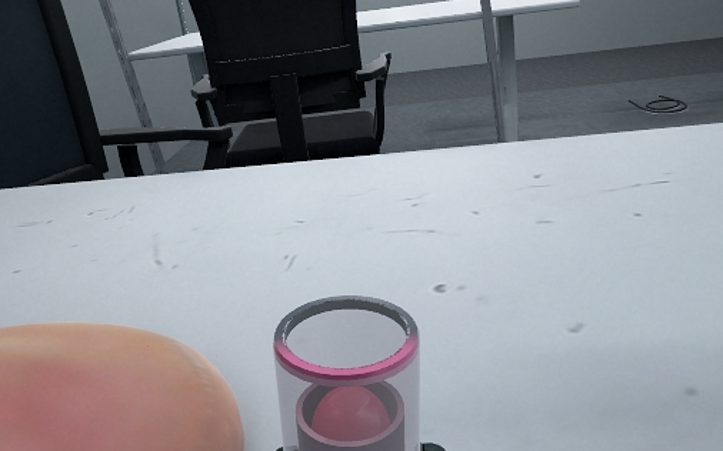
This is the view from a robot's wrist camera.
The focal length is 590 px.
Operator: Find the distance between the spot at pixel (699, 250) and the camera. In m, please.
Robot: 0.285
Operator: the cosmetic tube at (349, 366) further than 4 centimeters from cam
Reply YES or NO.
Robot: YES.
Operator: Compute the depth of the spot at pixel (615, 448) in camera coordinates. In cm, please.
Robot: 18.2
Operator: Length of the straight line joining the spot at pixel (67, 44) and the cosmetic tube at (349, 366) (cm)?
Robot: 120.7
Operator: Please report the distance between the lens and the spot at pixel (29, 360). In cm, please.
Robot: 16.0
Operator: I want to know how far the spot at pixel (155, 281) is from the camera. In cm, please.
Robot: 31.3
